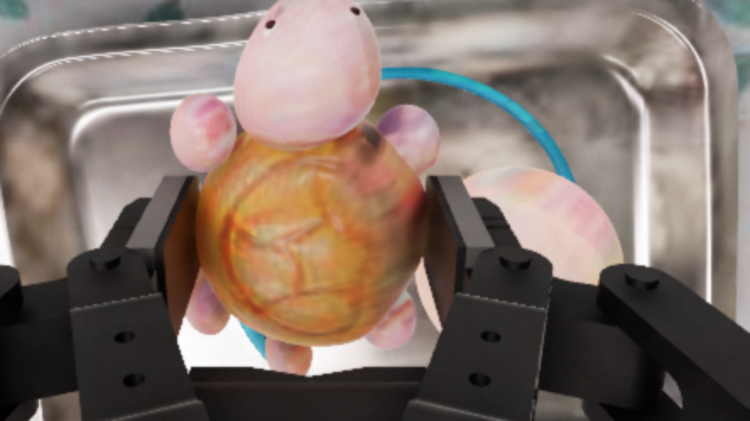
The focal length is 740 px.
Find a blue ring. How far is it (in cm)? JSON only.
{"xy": [548, 146], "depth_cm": 25.5}
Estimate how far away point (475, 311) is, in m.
0.097
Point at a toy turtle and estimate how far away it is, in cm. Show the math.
Pixel: (294, 224)
Edges: (201, 189), (429, 169)
Apparent size = sqrt((429 - 201)^2 + (189 - 169)^2) = 229 px
True size ≈ 4.8 cm
Depth = focal length * true size / apparent size = 740 * 4.8 / 229 = 15.5 cm
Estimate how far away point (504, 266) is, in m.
0.119
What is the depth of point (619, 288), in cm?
11.2
